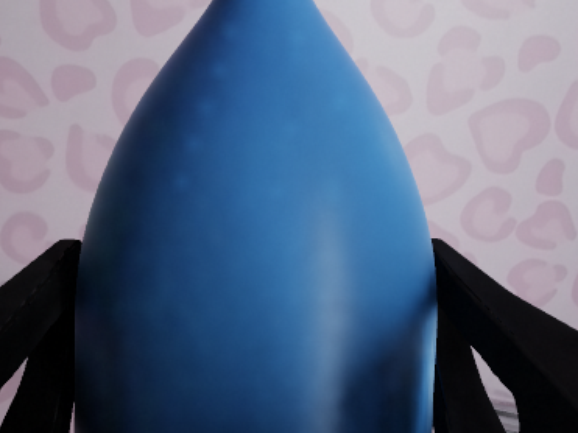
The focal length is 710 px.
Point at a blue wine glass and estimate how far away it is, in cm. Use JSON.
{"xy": [214, 330], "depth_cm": 12.0}
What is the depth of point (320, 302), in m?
0.120
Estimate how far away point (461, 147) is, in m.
0.653
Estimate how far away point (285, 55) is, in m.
0.129
